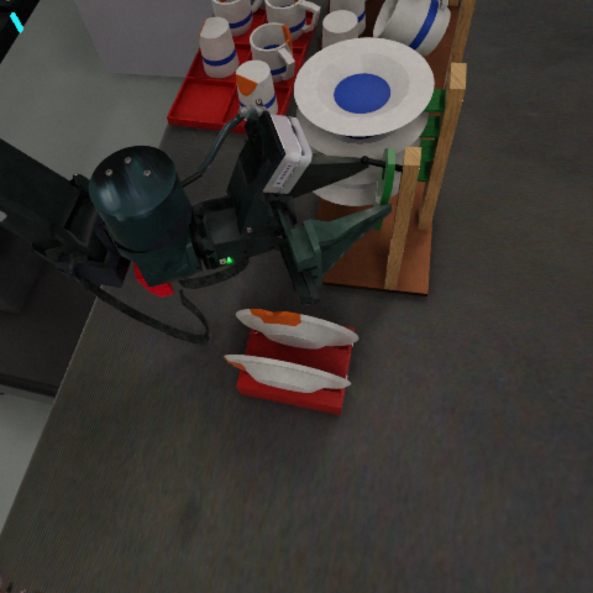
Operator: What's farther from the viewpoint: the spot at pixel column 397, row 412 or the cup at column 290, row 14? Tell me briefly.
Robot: The cup at column 290, row 14.
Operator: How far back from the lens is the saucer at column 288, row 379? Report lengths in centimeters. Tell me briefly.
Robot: 48.3 cm, roughly.
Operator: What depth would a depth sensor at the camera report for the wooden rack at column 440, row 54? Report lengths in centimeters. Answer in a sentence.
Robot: The camera is 75.9 cm from the wooden rack at column 440, row 54.
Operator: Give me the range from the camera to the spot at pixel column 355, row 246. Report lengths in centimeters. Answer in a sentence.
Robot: Its depth is about 63.7 cm.
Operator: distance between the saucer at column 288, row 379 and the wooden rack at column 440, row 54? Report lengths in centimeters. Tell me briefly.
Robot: roughly 52.4 cm
